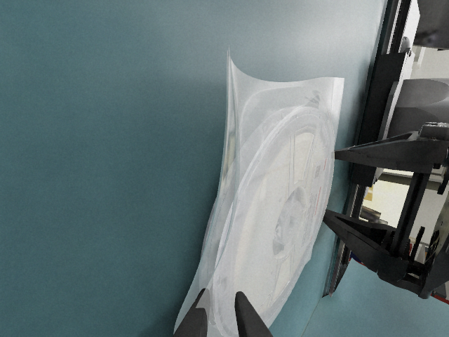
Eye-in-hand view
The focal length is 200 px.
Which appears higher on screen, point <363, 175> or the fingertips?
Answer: point <363, 175>
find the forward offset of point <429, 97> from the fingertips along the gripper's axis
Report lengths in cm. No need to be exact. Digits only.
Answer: 21
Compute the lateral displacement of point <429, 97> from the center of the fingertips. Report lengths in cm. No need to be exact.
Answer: right by 27
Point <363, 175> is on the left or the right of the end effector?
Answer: right
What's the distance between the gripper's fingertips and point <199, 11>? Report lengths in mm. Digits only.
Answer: 129
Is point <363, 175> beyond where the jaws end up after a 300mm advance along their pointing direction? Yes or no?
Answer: no
